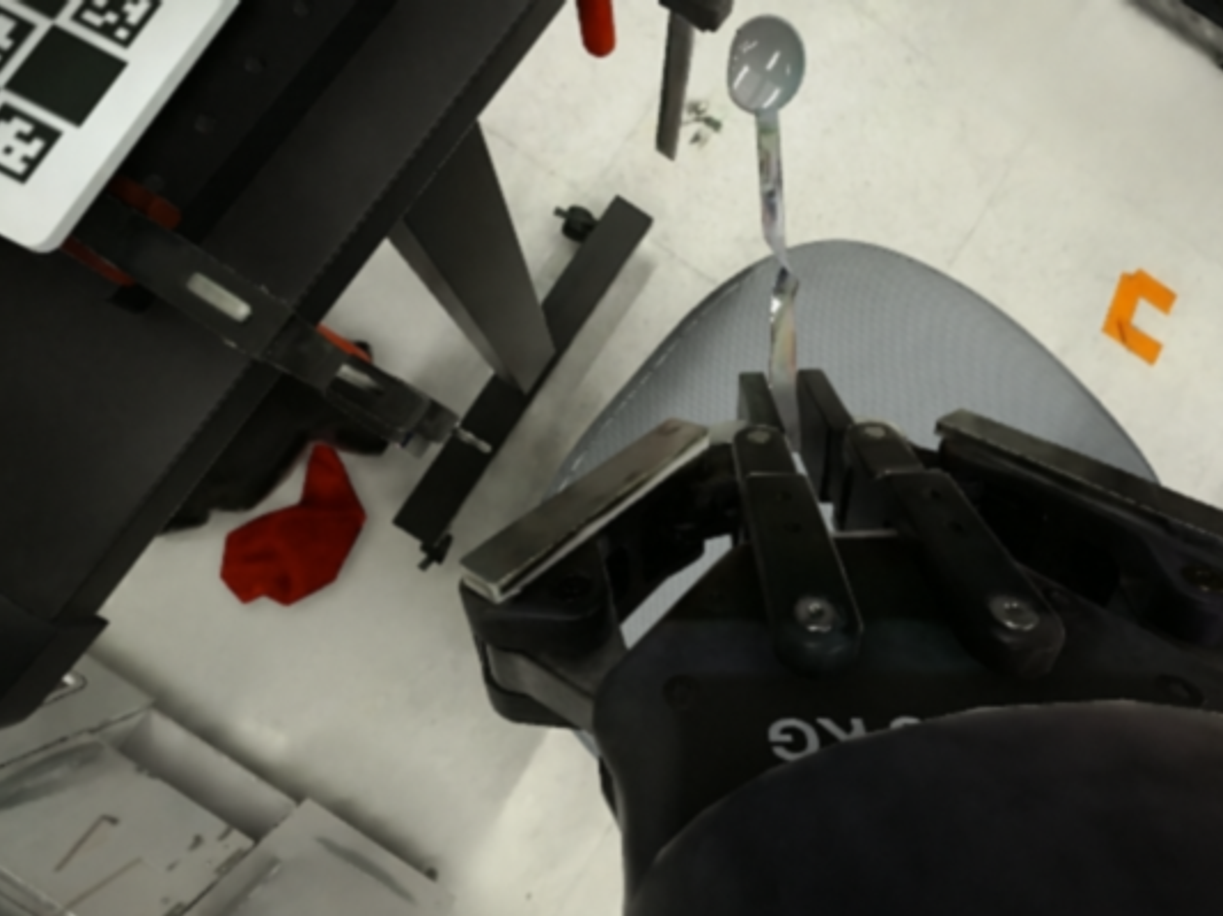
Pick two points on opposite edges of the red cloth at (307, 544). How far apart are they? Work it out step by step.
Actual size ~ 14.3 cm
Edge pixels: (273, 510), (337, 574)
Apparent size = sqrt((337 - 273)**2 + (574 - 510)**2) = 91 px
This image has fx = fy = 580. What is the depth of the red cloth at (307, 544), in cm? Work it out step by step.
Distance = focal length * actual size / apparent size = 580 * 14.3 / 91 = 91.1 cm
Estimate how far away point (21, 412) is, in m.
0.183
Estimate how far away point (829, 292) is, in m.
0.456
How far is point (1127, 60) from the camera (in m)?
1.169
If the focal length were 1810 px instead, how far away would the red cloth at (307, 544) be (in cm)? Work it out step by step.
Distance = focal length * actual size / apparent size = 1810 * 14.3 / 91 = 284.4 cm
